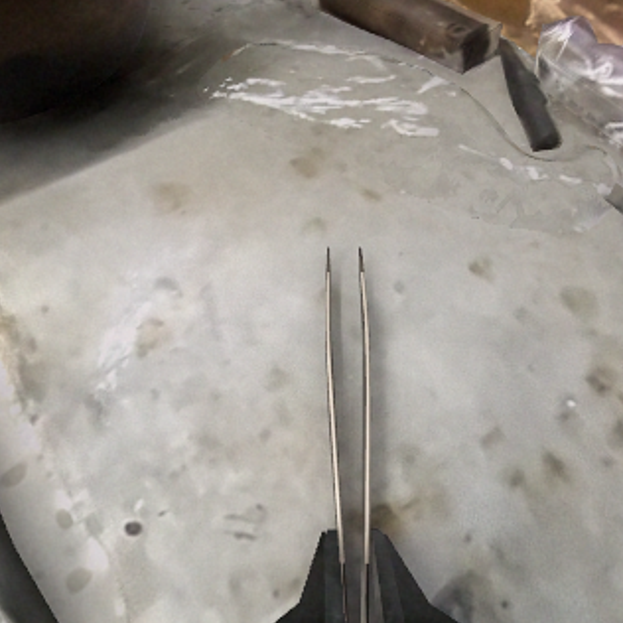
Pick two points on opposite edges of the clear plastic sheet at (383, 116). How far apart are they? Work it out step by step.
Actual size ≈ 19.0 cm
Opposite edges: (232, 51), (606, 213)
Size in the image = √((606 − 232)² + (213 − 51)²) = 408 px
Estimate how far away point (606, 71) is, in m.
0.216
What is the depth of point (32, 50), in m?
0.189
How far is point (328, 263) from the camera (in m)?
0.176
